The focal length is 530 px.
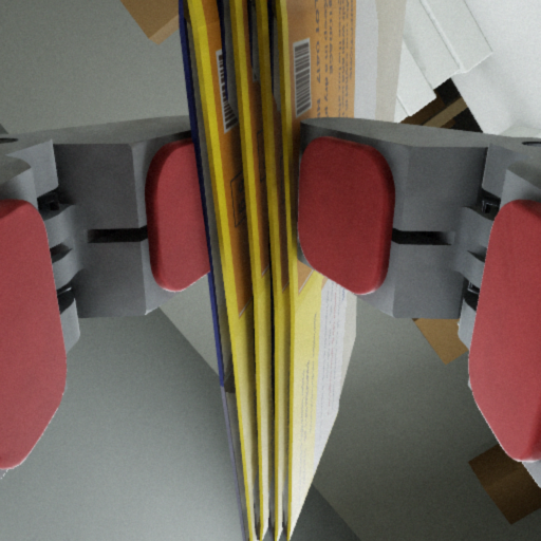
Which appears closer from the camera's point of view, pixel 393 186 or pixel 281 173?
pixel 393 186

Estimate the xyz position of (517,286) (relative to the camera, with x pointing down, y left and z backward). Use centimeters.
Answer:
(0.2, -3.0, -6.5)

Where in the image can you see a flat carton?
(249,117)

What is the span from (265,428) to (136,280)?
0.07 metres

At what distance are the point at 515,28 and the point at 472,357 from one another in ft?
2.93

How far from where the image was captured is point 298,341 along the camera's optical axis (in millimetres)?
150

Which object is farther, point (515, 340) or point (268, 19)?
point (268, 19)

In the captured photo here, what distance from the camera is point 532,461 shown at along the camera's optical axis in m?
0.06

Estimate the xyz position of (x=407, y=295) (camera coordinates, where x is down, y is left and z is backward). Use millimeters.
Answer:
(5, -27, -105)

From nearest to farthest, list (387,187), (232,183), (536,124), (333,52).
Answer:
(387,187) < (232,183) < (333,52) < (536,124)

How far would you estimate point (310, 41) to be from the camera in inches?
4.97

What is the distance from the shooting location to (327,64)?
142mm

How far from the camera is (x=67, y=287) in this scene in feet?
0.32

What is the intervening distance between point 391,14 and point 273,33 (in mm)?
132

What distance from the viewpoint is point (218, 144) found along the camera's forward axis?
0.358 ft

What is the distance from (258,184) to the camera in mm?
123

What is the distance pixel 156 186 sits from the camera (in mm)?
99

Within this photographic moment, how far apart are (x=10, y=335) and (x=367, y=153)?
0.226ft
